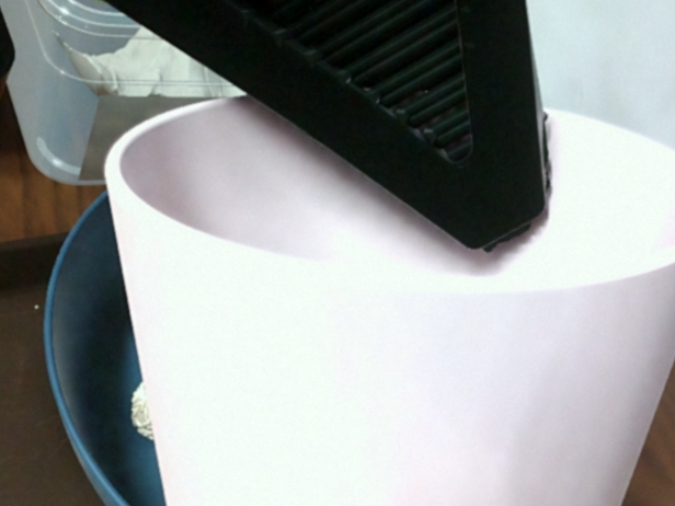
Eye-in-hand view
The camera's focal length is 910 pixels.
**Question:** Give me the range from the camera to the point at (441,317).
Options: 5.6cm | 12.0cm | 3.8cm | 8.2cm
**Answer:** 8.2cm

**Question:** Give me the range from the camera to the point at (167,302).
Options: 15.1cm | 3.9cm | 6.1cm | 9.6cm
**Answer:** 9.6cm

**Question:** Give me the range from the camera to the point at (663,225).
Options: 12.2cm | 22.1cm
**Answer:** 12.2cm

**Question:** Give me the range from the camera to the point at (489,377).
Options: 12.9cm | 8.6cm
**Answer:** 8.6cm

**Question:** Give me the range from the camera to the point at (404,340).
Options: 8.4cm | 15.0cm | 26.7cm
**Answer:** 8.4cm

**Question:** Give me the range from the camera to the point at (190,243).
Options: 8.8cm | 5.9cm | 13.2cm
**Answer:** 8.8cm

